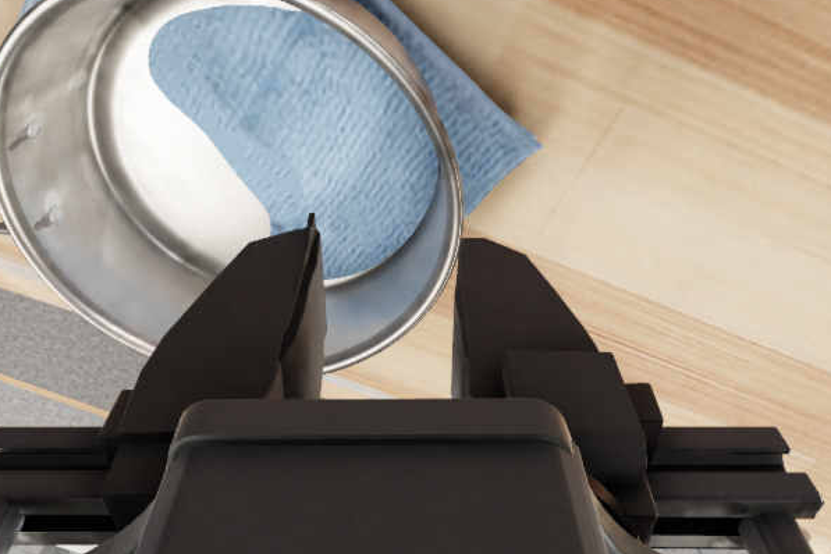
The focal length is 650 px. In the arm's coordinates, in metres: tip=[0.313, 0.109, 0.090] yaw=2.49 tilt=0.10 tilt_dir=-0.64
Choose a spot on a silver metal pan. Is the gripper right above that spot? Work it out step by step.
Silver metal pan: pixel (123, 227)
Going straight down, the gripper lands at: (409, 172)
Gap right in the image ≈ -0.072 m
Gap up in the image ≈ -0.019 m
Image right, in the arm's axes = (cos(yaw), sin(yaw)) = (cos(2.49), sin(2.49)) = (-0.795, 0.606)
Image up, in the arm's axes = (-sin(yaw), cos(yaw)) = (-0.606, -0.795)
Move = gap right * image right + gap up * image up = -0.072 * (-0.795, 0.606) + (-0.019) * (-0.606, -0.795) = (0.069, -0.029) m
Target = tip + move = (0.313, 0.109) + (0.069, -0.029) = (0.382, 0.080) m
Length of the move = sqrt(0.069^2 + (-0.029)^2) = 0.075 m
Lined up (within 0.02 m)? 0.075 >= 0.02, so no
